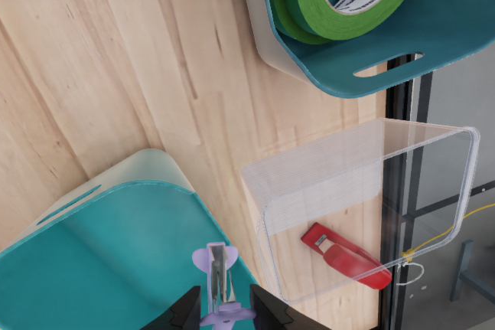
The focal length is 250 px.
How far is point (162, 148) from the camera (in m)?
0.29
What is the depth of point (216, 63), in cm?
26.7
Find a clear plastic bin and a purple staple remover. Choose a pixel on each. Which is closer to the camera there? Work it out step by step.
Clear plastic bin: pixel (411, 177), depth ≈ 32.7 cm
Purple staple remover: pixel (216, 266), depth ≈ 15.7 cm
Depths: 15.7 < 32.7
Closer: purple staple remover
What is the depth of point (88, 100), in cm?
25.5
